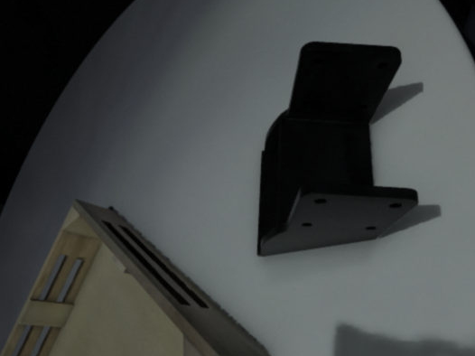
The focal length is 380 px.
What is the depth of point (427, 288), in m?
0.21
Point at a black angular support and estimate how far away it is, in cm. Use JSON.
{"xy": [330, 191], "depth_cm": 17.5}
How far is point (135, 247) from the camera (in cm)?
36.7
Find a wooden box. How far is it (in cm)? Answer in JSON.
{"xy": [130, 323], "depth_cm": 38.1}
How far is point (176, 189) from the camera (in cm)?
40.4
